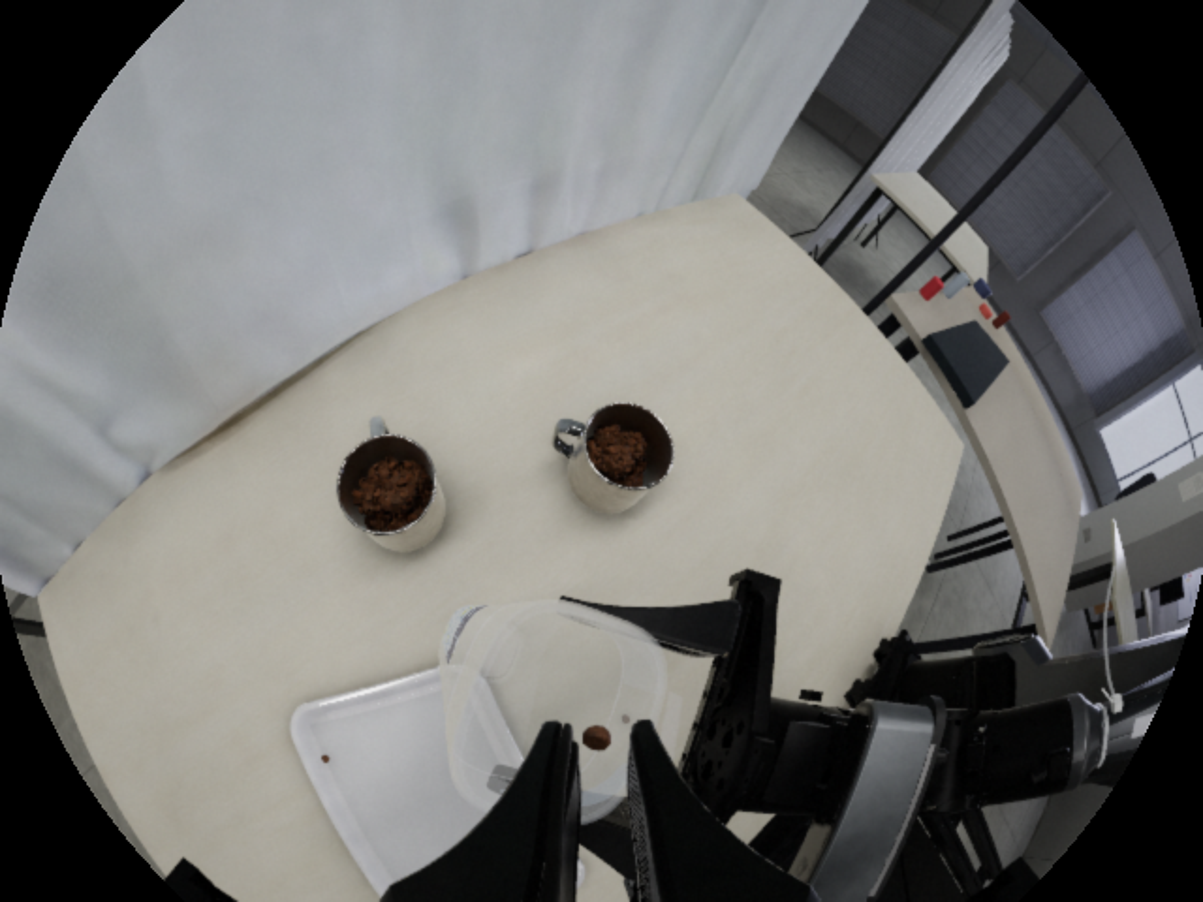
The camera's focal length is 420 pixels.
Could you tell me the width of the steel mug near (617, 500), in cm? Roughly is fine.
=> 10 cm
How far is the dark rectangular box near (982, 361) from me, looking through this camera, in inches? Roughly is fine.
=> 31 in
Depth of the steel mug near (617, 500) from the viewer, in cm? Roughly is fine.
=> 37 cm
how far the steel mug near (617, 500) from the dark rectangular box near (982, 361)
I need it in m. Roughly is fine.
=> 1.12 m
